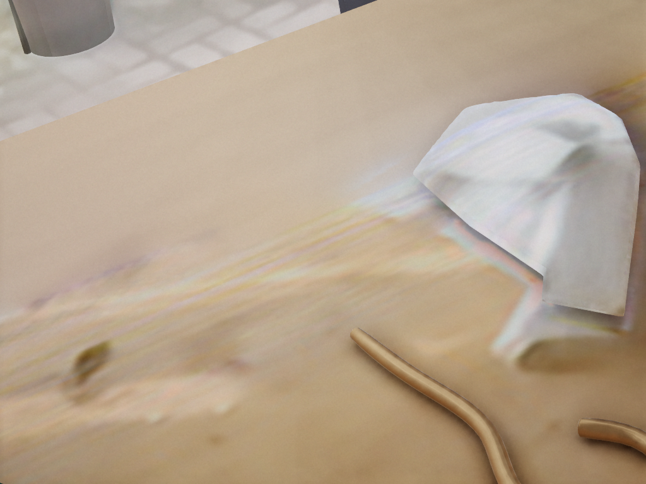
Question: Depth estimate for the brown hook at (384,355), please.
Answer: 0.336 m

Question: Please identify which of the surface at (614,471) and the white folded paper at (510,186) is nearest the camera.
Answer: The surface at (614,471)

Question: The surface at (229,117) and the surface at (254,309): which is further from the camera?
Answer: The surface at (229,117)

Question: Give me the direct distance from the surface at (254,309) to the brown hook at (384,355).
Answer: 0.046 m

Question: Range to the surface at (557,245)?
Answer: 0.348 m

